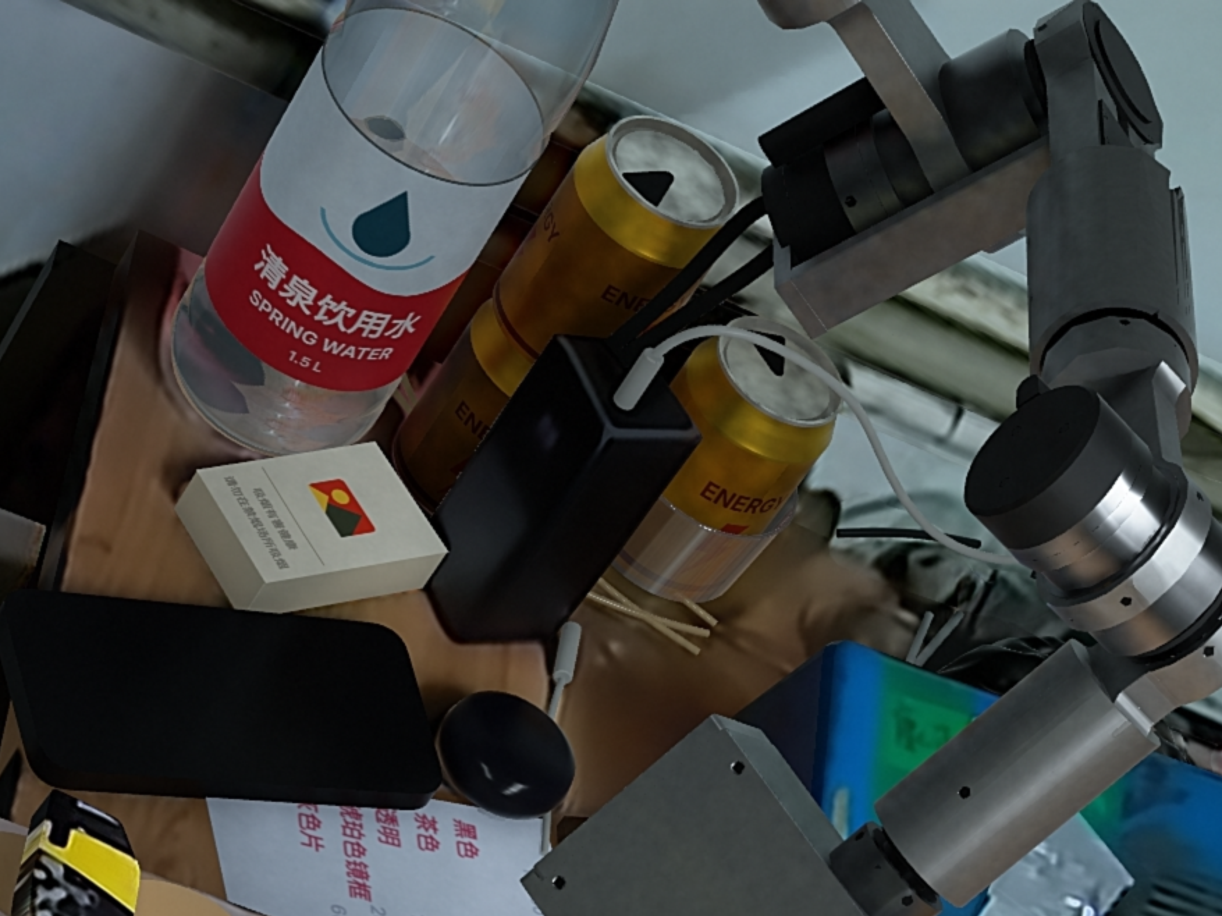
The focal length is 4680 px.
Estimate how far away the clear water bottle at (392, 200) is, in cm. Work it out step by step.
Actual size ≈ 8.9 cm
Opposite edges: (274, 131), (480, 252)
Size in the image = sqrt((480 - 274)^2 + (252 - 131)^2) = 239 px
Depth = focal length * actual size / size in the image = 4680 * 8.9 / 239 = 174.3 cm
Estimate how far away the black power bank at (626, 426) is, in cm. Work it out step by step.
Actual size ≈ 6.8 cm
Opposite edges: (535, 360), (681, 467)
Size in the image = sqrt((681 - 535)^2 + (467 - 360)^2) = 181 px
Depth = focal length * actual size / size in the image = 4680 * 6.8 / 181 = 175.8 cm
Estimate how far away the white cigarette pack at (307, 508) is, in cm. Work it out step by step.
Actual size ≈ 6.2 cm
Opposite edges: (299, 453), (323, 605)
Size in the image = sqrt((323 - 299)^2 + (605 - 453)^2) = 154 px
Depth = focal length * actual size / size in the image = 4680 * 6.2 / 154 = 188.4 cm
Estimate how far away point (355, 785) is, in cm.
171.7
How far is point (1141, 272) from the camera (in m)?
1.48
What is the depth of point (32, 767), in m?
1.66
